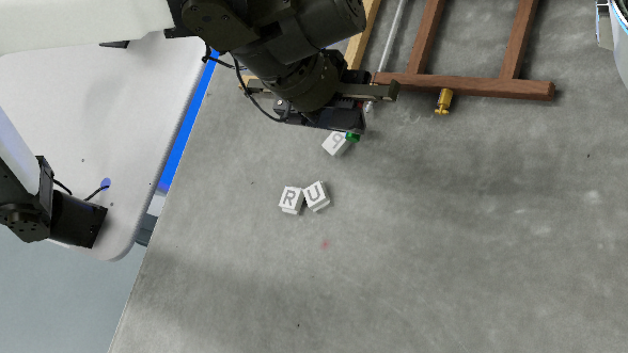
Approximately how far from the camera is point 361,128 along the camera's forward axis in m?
0.675

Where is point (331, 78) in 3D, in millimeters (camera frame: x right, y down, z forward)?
(16, -89, 587)

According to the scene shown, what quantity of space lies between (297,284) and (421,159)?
0.183m

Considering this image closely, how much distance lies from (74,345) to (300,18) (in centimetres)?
165.6

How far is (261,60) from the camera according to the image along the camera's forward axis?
0.526 meters

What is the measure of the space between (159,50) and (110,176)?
19.2 cm

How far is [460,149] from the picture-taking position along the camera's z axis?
0.637m

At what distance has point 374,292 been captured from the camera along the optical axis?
24.78 inches

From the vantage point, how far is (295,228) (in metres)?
0.704

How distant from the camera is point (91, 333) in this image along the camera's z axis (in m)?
1.862

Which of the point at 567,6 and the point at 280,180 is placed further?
the point at 280,180

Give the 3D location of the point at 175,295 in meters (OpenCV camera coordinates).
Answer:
(-0.161, 0.139, 0.756)

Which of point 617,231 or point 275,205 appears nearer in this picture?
point 617,231

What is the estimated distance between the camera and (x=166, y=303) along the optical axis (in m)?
0.759

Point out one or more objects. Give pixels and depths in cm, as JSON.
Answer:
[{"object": "rod", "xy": [385, 61], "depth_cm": 70.9}]

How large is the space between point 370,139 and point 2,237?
1919 millimetres

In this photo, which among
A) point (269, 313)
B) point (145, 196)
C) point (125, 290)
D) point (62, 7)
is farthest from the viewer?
point (125, 290)

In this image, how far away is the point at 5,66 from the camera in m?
1.109
